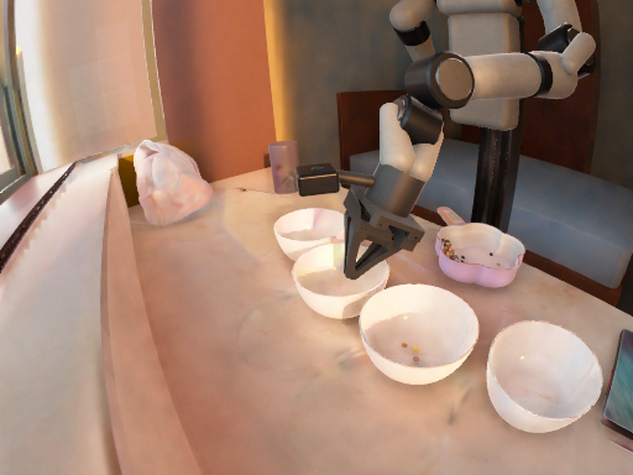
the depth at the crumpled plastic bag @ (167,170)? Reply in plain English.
Around 67.1cm.
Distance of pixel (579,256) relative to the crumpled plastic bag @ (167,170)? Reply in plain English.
I get 158.4cm.
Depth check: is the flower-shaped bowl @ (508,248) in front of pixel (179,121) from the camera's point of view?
yes
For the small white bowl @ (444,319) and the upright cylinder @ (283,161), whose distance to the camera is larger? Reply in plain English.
The more distant is the upright cylinder.
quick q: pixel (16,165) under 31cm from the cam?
no
